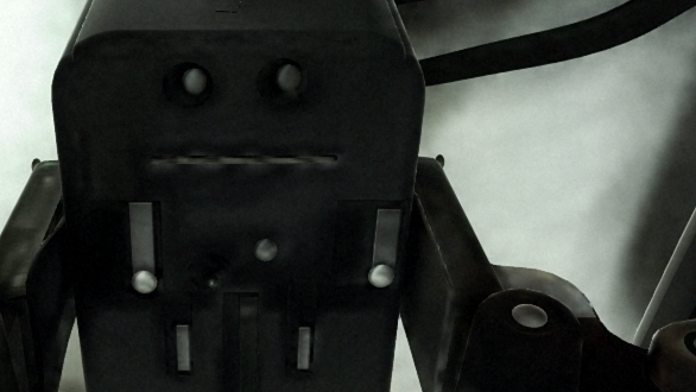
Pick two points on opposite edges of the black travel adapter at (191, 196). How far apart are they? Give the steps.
Real size: about 4.8 cm
Edge pixels: (62, 196), (413, 196)
Size in the image = 413 - 62 = 351 px
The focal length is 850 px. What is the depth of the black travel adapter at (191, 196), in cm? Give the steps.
Depth = focal length * real size / size in the image = 850 * 4.8 / 351 = 11.6 cm
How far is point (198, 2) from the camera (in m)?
0.115
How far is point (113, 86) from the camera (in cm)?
10.9
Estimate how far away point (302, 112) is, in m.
0.111
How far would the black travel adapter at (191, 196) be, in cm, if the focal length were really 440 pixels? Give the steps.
Depth = focal length * real size / size in the image = 440 * 4.8 / 351 = 6.0 cm
